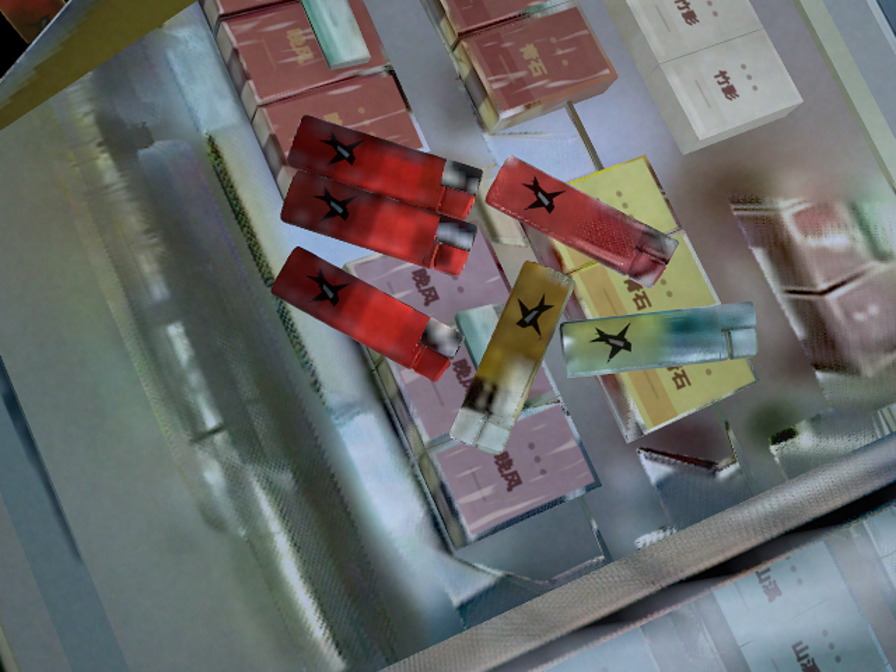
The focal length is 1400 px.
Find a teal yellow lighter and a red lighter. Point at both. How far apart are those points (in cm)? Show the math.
Teal yellow lighter: at (693, 328), depth: about 57.7 cm
Red lighter: at (375, 314), depth: about 57.9 cm
Offset in the image plane: about 13.1 cm
Depth offset = 57.9 - 57.7 = 0.2 cm
Distance = sqrt(offset in the image plane^2 + depth offset^2) = sqrt(13.1^2 + 0.2^2) = 13.1 cm
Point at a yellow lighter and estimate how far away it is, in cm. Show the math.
Location: (536, 297)
Opposite edges: (475, 444), (551, 269)
Size in pixels = sqrt((551 - 475)^2 + (444 - 269)^2) = 191 px
Actual size: about 7.9 cm
Depth = focal length * actual size / size in pixels = 1400 * 7.9 / 191 = 57.9 cm
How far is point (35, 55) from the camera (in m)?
0.565
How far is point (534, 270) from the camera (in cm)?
58.1
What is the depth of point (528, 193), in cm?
58.6
